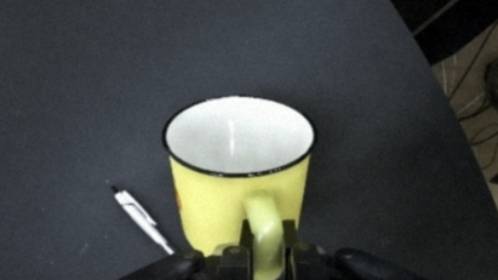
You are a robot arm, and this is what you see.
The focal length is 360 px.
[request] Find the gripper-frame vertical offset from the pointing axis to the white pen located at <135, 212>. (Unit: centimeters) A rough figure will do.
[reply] 3 cm down
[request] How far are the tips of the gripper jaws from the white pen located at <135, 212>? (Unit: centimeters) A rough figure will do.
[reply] 17 cm
